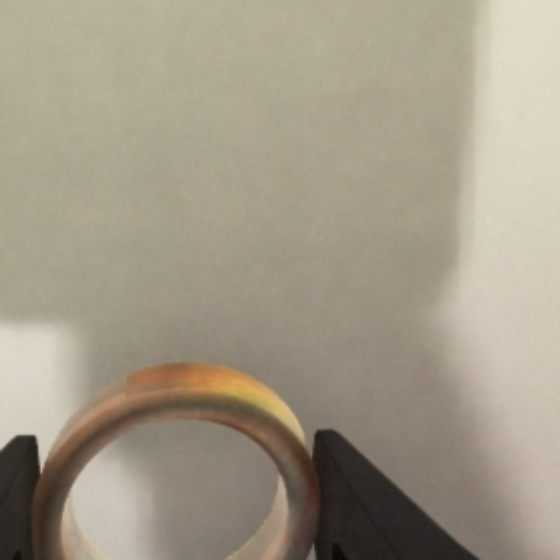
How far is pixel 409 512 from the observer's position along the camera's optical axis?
0.082 m

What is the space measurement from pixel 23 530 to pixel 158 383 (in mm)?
25

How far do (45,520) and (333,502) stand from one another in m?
0.038

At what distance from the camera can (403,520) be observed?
8.0 centimetres

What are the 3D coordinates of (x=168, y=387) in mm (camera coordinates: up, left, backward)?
(-15, 15, -97)

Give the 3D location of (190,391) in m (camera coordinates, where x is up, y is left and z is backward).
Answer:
(-0.015, 0.012, -0.097)

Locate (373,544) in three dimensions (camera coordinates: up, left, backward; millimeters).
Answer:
(-28, -9, -80)

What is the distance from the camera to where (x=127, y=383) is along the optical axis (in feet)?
0.331

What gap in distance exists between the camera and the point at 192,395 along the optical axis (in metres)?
0.097

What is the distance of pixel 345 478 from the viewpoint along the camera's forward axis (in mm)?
90

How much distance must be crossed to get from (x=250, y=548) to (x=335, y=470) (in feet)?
0.091

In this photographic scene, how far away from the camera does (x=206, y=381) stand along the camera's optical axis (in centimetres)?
10.0

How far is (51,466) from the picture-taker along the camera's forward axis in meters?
0.096

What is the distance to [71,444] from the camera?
0.313 feet

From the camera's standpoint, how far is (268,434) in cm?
10.0

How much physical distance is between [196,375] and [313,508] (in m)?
0.024

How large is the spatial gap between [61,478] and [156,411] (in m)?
0.016
